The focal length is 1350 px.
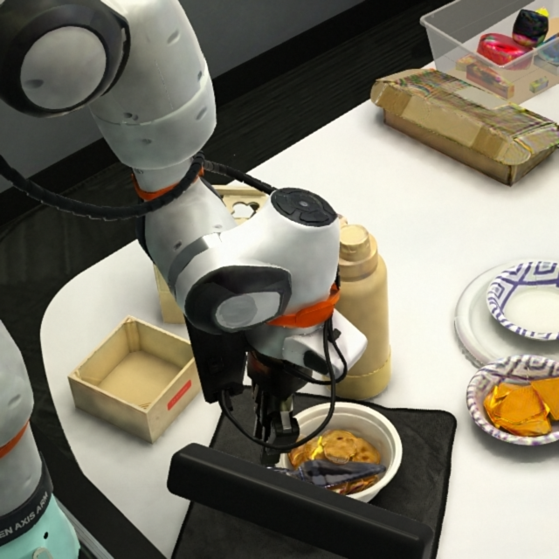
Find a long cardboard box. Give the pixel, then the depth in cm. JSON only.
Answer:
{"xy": [445, 100], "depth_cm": 212.6}

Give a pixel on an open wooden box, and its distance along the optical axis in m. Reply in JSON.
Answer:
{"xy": [154, 385], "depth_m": 1.821}

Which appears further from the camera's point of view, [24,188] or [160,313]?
[160,313]

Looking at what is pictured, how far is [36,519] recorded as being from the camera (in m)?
1.356

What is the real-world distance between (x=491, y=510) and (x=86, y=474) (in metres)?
0.509

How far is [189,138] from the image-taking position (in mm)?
1177

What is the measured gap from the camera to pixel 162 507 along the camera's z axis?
167.5 cm

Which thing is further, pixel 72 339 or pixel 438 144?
pixel 438 144

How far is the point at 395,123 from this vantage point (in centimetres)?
219.5

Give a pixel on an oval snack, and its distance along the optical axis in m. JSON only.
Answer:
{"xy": [333, 453], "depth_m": 1.656}

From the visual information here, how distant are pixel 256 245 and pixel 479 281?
0.649 m

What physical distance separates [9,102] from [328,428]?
80.0 centimetres

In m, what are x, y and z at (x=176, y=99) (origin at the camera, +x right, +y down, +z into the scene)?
(-0.086, -0.152, 1.142)

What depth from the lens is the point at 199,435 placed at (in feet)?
5.762

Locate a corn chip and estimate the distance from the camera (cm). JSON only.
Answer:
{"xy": [519, 401], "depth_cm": 172.7}

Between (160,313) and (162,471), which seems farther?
(160,313)

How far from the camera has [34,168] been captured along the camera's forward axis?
10.723 ft

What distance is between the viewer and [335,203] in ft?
6.822

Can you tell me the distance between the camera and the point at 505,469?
1.677 m

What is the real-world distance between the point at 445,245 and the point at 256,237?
708 mm

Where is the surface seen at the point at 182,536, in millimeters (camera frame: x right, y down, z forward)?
(-117, 310, 1634)
